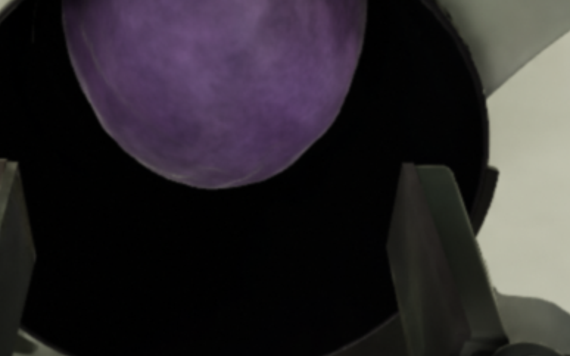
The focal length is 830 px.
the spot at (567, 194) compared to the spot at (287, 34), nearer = The spot at (287, 34)
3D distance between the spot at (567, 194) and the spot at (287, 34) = 7 inches
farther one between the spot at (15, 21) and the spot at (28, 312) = The spot at (15, 21)
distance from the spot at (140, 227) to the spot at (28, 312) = 2 inches
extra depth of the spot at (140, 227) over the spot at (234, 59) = 3 inches
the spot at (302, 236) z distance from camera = 9 inches
